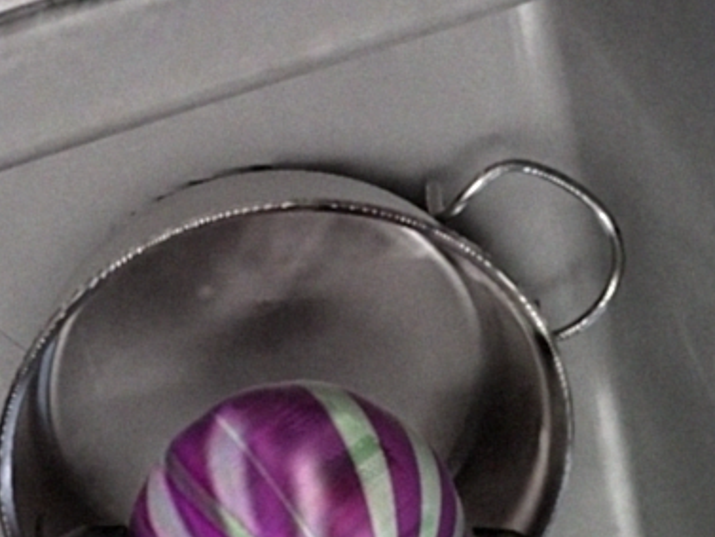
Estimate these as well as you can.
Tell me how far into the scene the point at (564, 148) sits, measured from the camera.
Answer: Looks like 192 millimetres.
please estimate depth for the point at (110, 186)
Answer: Somewhere near 180 millimetres.
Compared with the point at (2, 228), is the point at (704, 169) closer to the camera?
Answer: Yes.
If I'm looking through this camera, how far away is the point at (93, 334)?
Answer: Roughly 188 millimetres from the viewpoint.
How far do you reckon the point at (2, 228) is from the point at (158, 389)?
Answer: 41 millimetres
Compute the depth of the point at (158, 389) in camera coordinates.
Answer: Roughly 195 millimetres from the viewpoint.
